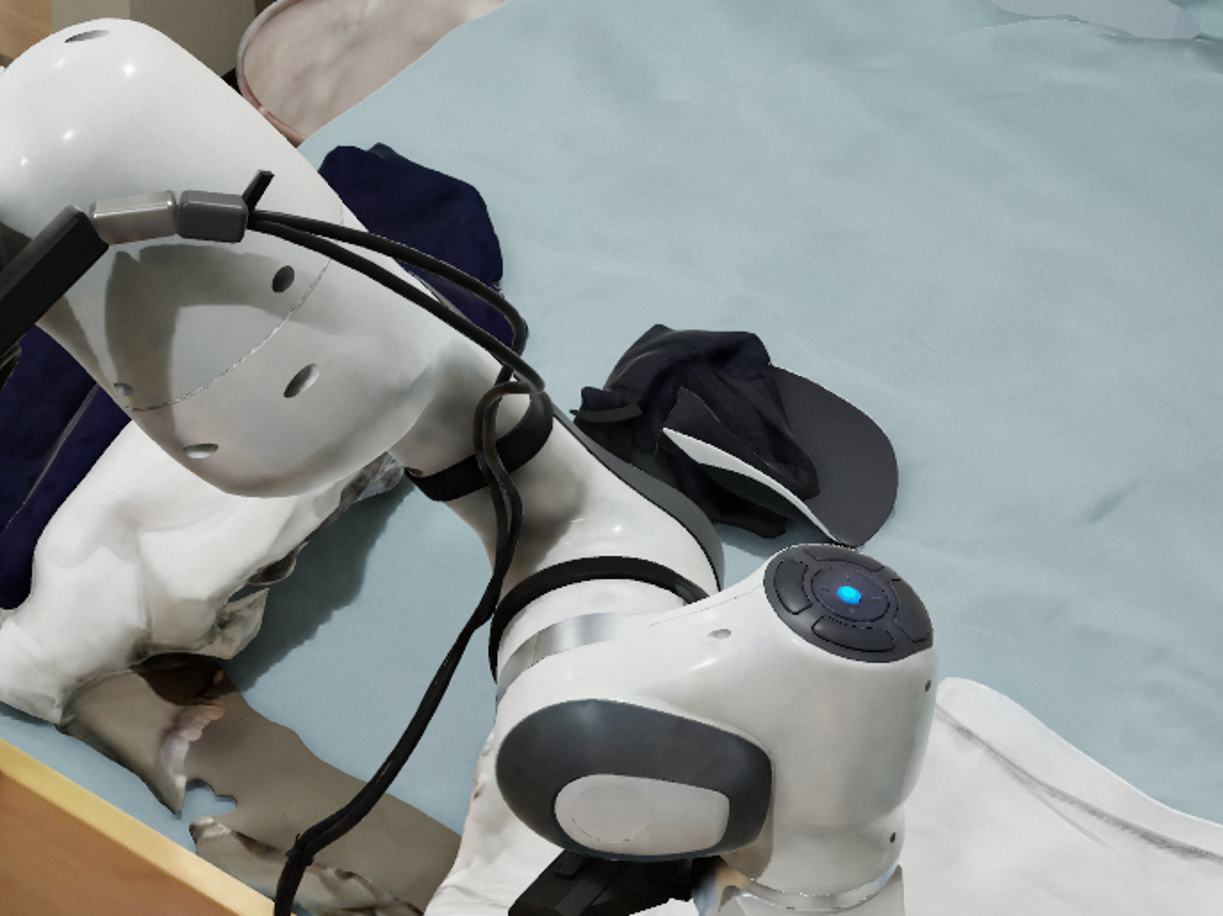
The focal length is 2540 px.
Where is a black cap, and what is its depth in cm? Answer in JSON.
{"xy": [762, 451], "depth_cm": 169.0}
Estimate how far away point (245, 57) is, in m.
2.731
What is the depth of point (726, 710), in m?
1.009
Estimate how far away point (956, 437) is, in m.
1.746
